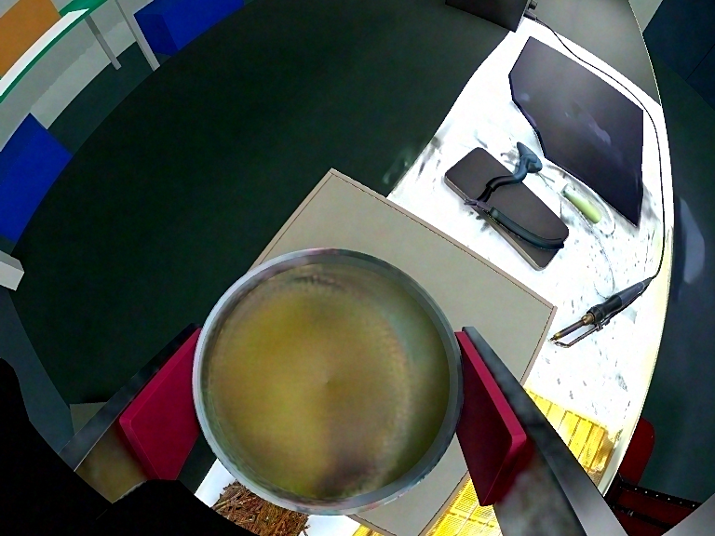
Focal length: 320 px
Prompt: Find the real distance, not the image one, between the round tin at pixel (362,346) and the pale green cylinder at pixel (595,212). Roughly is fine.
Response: Best guess: 40 centimetres.

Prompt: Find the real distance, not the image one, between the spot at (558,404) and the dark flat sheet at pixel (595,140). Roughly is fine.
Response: Best guess: 41 centimetres.

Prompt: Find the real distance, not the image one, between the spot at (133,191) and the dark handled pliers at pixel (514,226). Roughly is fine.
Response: Best guess: 50 centimetres.

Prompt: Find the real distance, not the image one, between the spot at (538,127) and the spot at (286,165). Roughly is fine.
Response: Best guess: 37 centimetres.

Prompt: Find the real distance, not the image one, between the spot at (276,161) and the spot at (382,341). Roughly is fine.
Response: Best guess: 34 centimetres.

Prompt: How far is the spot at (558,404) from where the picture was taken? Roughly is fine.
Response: It's about 27 centimetres away.

